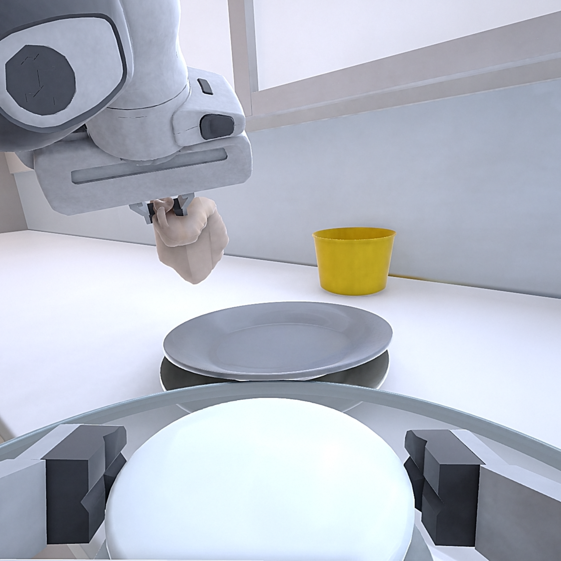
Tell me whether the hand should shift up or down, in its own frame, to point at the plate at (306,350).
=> down
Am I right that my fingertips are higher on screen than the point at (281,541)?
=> yes
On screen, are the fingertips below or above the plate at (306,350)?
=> below
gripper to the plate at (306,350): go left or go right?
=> right
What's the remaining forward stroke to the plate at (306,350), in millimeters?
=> 235
